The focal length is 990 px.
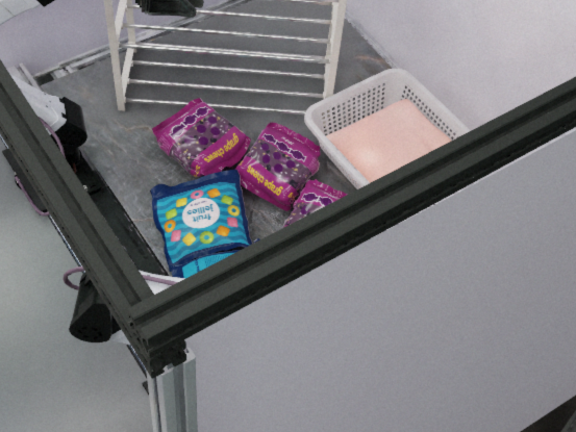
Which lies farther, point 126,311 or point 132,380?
point 132,380

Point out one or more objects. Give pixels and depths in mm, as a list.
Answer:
- blue candy bag (216, 214): 1909 mm
- purple candy bag (222, 148): 2008 mm
- white plastic basket (394, 85): 2121 mm

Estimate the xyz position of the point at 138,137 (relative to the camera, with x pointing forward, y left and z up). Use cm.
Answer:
(208.4, 31.5, 16.4)

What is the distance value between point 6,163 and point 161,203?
1.115 feet

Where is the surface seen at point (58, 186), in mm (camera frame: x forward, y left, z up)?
(811, 187, 24)

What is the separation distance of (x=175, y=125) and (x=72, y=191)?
4.019ft

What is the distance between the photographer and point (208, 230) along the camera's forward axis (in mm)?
1892

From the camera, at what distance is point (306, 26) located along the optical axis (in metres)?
2.31

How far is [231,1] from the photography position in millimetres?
2399

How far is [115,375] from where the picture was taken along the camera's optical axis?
5.758ft

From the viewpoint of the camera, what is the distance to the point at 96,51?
2.26 m

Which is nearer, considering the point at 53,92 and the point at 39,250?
the point at 39,250

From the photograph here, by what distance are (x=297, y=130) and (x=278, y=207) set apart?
210 mm

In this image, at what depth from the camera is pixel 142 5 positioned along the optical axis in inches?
63.05

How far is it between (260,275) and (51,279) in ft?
3.99

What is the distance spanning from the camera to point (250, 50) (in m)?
2.25

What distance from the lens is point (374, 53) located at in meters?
2.27

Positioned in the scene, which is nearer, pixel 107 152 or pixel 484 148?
pixel 484 148
